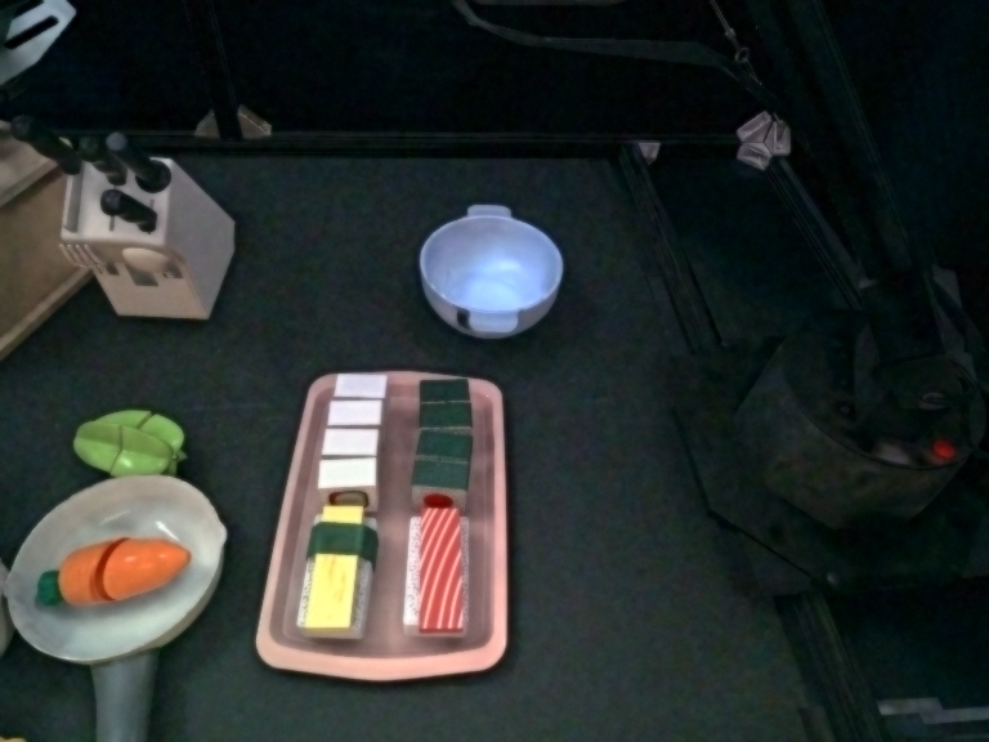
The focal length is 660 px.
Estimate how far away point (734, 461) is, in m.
0.456
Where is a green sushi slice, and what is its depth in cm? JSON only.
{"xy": [432, 416], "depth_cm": 46.4}
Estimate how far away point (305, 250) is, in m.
0.621
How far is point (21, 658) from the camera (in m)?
0.383
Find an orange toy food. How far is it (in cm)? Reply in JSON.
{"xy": [144, 571], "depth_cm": 38.8}
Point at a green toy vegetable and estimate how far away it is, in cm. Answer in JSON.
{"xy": [101, 439], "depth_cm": 44.0}
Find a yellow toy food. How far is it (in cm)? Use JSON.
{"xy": [325, 599], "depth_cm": 38.2}
